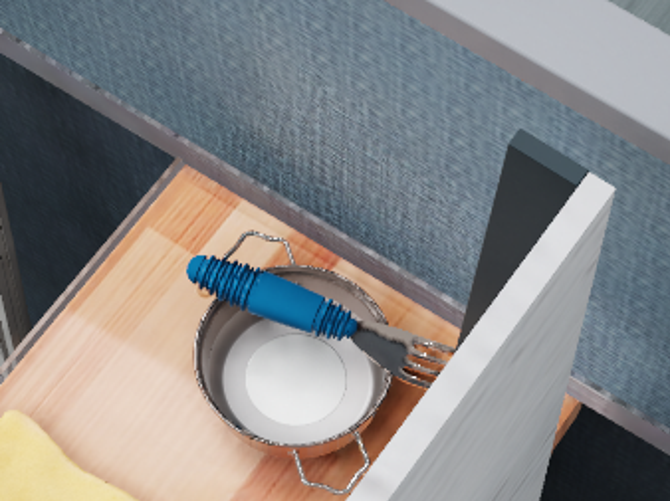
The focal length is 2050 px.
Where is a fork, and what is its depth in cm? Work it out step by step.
Pixel: (286, 309)
Endpoints: (186, 265), (413, 358)
Size in the image = sqrt((413 - 186)^2 + (358 - 265)^2) = 245 px
Real size: about 12.4 cm
Depth = focal length * real size / size in the image = 2050 * 12.4 / 245 = 103.8 cm
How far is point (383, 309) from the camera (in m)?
1.10
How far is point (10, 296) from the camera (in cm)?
138.1
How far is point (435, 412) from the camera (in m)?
0.71
